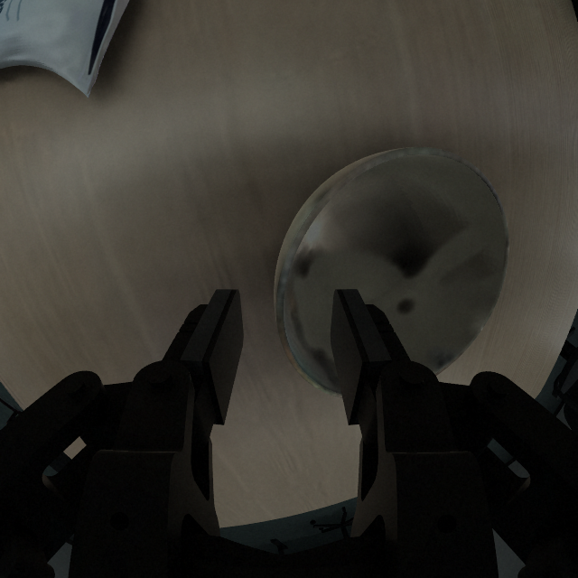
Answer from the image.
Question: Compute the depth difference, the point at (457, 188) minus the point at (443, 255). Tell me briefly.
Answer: Estimated -0.035 metres.

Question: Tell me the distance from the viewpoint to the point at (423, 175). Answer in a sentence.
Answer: It's roughly 0.114 metres from the lens.

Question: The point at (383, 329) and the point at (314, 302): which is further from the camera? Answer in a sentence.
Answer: It would be the point at (314, 302).

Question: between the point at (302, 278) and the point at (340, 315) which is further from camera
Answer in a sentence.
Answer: The point at (302, 278) lies farther out.

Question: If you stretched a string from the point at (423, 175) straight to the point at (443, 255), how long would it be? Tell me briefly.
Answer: About 0.053 metres apart.

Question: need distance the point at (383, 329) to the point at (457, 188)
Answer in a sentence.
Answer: It's about 0.087 metres.

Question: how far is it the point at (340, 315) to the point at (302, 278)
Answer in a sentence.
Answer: I get 0.064 metres.

